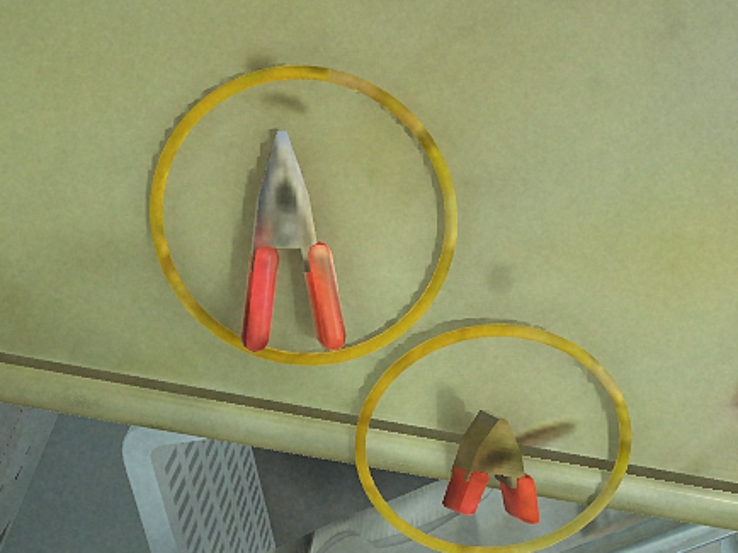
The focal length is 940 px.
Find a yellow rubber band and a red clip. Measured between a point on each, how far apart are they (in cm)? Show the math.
Yellow rubber band: at (434, 153), depth ≈ 13.9 cm
Red clip: at (519, 495), depth ≈ 16.0 cm
Difference in the image plane ≈ 5.6 cm
Depth difference = 16.0 − 13.9 = 2.1 cm
Total distance = √(difference in the image plane² + depth difference²) = √(5.6² + 2.1²) = 6.0 cm
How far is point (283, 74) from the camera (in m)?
0.13
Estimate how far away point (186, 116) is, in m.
0.14
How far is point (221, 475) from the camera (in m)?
0.80
